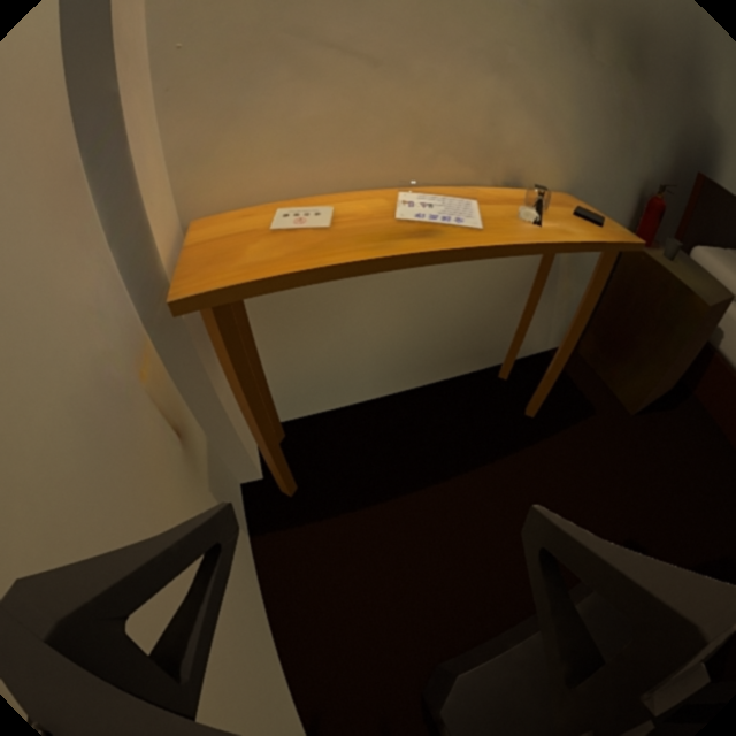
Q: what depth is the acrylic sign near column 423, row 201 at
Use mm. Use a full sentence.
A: The distance from the camera to the acrylic sign near column 423, row 201 is 559 mm.
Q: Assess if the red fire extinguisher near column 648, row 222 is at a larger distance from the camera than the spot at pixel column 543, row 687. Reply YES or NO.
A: YES
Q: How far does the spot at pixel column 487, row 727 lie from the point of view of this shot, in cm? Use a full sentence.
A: The camera sees the spot at pixel column 487, row 727 at a depth of 34.8 cm.
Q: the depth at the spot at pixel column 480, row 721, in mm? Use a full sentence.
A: The spot at pixel column 480, row 721 has a depth from the camera of 359 mm.
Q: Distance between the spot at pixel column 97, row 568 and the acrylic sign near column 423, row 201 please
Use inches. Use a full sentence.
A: The spot at pixel column 97, row 568 and the acrylic sign near column 423, row 201 sit about 25.1 in from each other.
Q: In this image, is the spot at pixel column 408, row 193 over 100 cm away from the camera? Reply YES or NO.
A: NO
